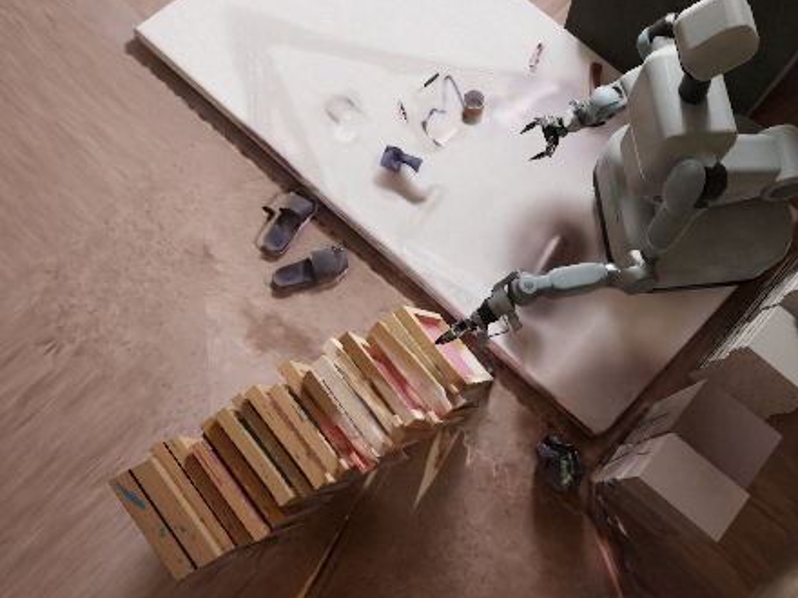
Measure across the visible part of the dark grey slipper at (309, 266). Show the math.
True size ≈ 27.5 cm
Edge pixels: (272, 275), (348, 258)
Size in the image = sqrt((348 - 272)^2 + (275 - 258)^2) = 78 px
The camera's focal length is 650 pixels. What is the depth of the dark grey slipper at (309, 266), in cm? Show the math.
Distance = focal length * true size / size in the image = 650 * 27.5 / 78 = 229.2 cm
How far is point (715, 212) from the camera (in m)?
2.153
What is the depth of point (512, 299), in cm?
183.4
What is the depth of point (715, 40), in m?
1.385
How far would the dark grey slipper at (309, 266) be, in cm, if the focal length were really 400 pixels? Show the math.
Distance = focal length * true size / size in the image = 400 * 27.5 / 78 = 141.0 cm
